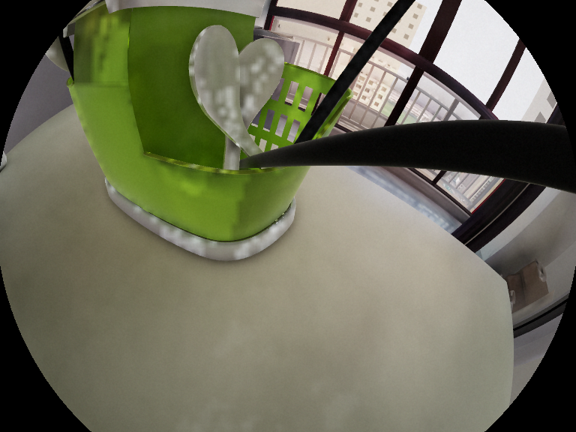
**how far apart point (x=301, y=83) and the white spoon at pixel (x=216, y=91)
Use m.**
About 0.067 m

**Which of these is closer to the viewer: the white spoon at pixel (x=216, y=91) or point (x=328, y=143)?**
Point (x=328, y=143)

**Estimate how far point (x=328, y=143) lies from point (x=197, y=336) in the physical scene. Use m.**
About 0.149 m

